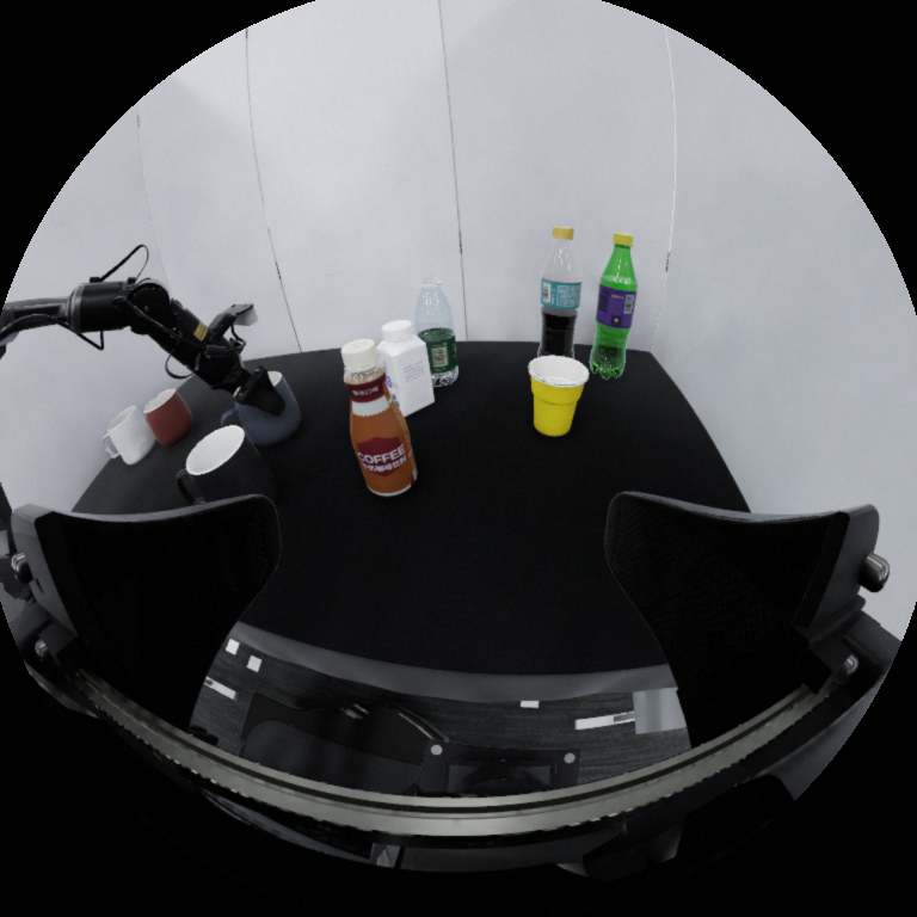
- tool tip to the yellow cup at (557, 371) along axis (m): 0.335
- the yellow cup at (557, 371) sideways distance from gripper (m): 0.133 right
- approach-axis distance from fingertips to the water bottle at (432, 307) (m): 0.379
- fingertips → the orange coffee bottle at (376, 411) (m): 0.213
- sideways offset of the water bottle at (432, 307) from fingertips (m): 0.031 left
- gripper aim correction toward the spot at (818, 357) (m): 0.379 right, 0.104 up
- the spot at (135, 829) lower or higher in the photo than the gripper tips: lower
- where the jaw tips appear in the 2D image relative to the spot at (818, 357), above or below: below
